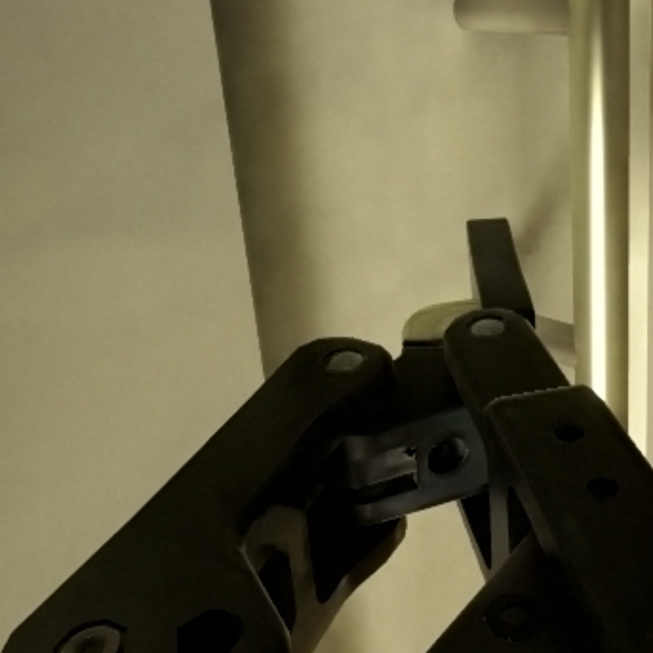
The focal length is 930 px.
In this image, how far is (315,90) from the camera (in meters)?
0.168

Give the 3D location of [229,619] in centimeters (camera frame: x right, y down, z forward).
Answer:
(-0.8, 2.4, 8.4)

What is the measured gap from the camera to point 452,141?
203 mm

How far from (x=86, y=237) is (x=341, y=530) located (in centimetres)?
5.2

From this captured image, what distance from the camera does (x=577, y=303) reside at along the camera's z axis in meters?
0.200

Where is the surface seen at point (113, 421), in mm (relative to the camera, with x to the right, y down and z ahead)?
(-31, 13, 142)

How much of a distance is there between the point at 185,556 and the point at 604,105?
0.414 ft

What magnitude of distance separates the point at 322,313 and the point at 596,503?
10.6 cm

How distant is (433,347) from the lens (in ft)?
0.426

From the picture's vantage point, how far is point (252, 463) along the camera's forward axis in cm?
10.2

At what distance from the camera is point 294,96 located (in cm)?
16.4

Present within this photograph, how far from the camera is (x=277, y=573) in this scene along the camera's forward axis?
0.348 feet

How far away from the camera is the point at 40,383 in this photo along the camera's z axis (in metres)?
0.132

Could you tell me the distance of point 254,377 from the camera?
162 millimetres

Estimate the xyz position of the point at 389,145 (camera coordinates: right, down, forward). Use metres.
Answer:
(0.013, -0.037, 0.187)
